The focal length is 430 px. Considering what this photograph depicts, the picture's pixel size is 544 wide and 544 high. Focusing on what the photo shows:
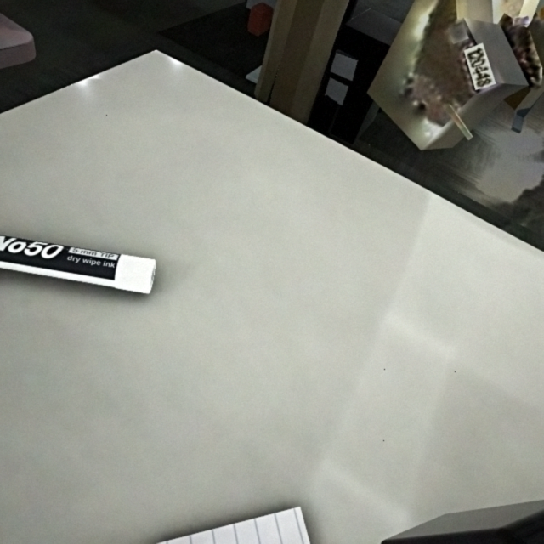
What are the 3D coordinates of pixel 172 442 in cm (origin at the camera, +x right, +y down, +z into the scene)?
(-4.4, 7.5, 18.9)

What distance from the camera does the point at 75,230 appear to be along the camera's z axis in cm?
25.0

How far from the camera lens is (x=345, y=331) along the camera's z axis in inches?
9.98

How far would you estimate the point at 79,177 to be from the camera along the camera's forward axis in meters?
0.278

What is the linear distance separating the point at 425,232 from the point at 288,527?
0.237m

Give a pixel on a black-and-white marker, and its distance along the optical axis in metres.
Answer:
(63,257), 0.215 metres

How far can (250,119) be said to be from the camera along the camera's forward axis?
0.374 m

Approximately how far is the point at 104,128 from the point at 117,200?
0.077m

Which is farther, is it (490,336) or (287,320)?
(490,336)

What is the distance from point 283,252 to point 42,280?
14.1 centimetres

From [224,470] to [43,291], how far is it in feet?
0.418

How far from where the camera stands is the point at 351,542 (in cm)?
18.2

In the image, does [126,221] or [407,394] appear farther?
[126,221]

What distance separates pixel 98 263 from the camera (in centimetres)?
21.8

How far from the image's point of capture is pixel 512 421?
9.57 inches

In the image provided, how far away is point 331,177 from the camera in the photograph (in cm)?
35.0

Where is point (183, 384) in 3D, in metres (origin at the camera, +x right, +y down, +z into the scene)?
(-0.043, 0.054, 0.207)

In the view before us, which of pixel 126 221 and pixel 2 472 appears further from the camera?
pixel 126 221
